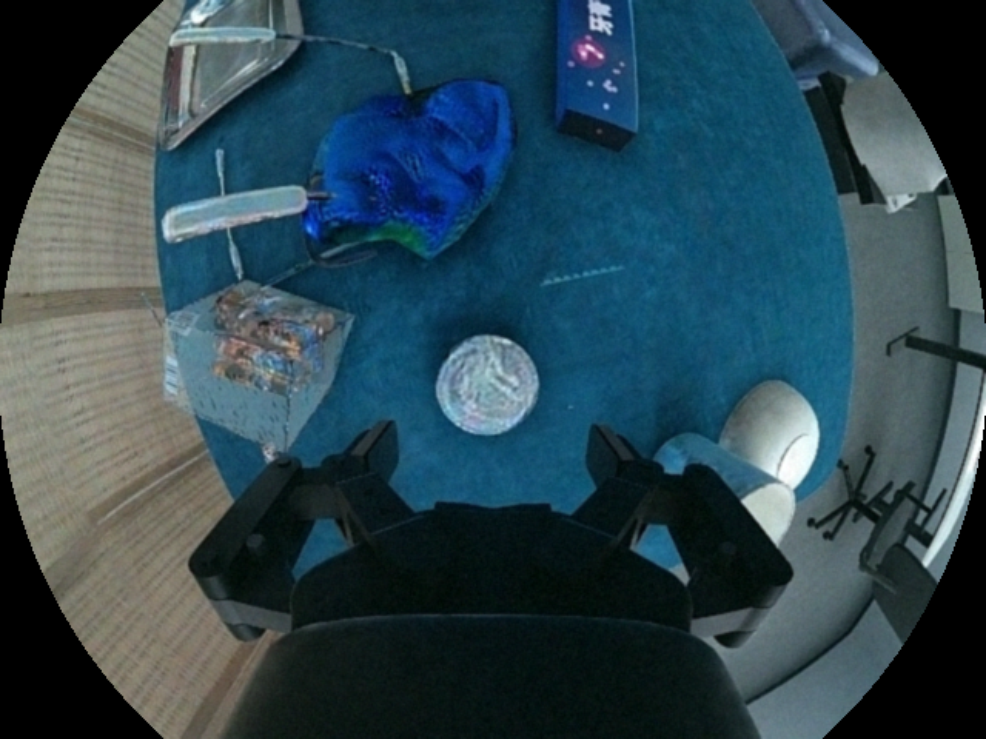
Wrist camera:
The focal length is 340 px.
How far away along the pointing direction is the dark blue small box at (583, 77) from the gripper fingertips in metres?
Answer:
0.053 metres
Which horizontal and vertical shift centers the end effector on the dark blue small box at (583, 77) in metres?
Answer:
0.058 metres to the right, then 0.211 metres up
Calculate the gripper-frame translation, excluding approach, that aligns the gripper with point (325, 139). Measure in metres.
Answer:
0.111 metres to the left, then 0.175 metres up
